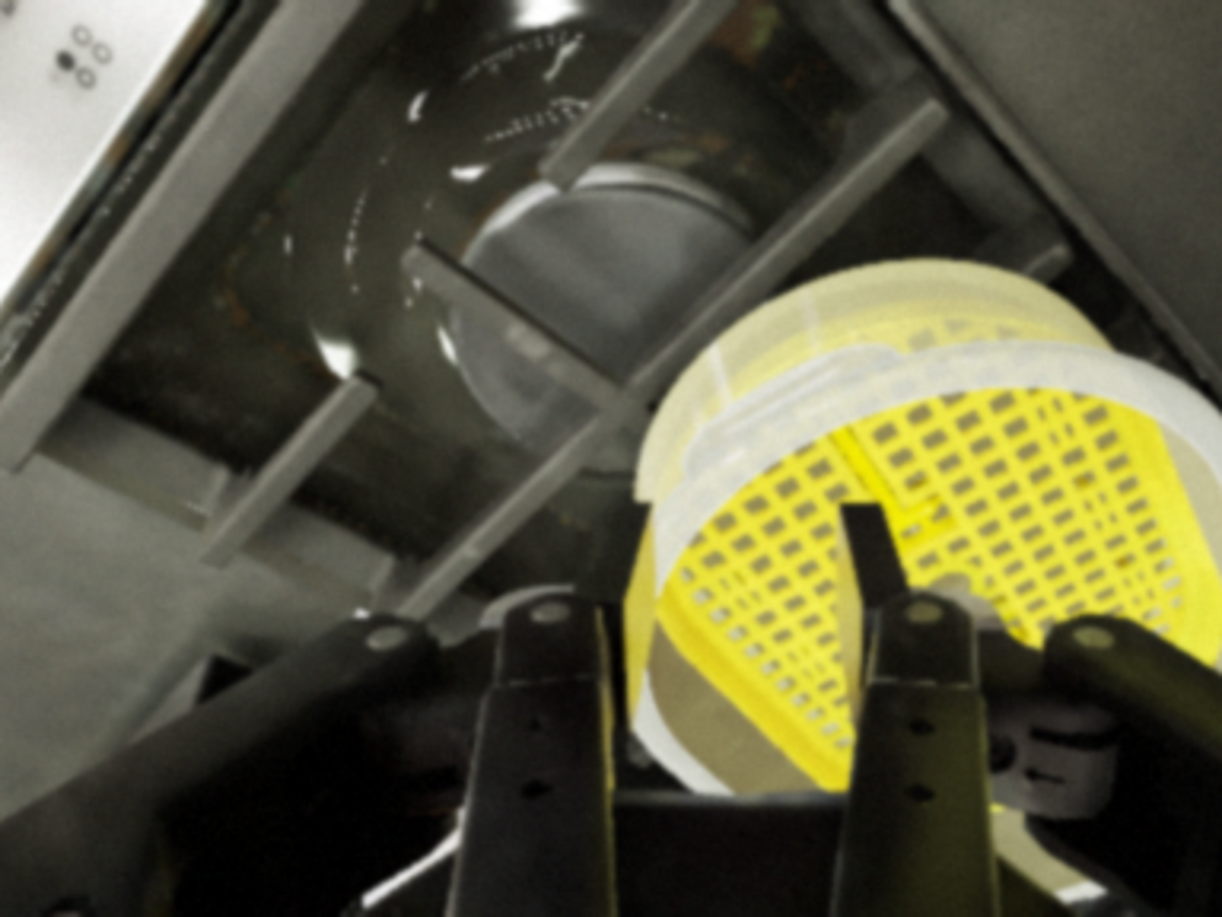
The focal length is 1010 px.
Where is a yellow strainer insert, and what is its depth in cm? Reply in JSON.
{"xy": [736, 679], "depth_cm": 33.3}
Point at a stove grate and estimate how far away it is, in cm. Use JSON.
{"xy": [224, 491], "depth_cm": 31.7}
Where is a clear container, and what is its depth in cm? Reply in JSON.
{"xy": [803, 374], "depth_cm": 21.5}
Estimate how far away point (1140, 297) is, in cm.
29.5
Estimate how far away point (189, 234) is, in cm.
24.3
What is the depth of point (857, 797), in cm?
8.2
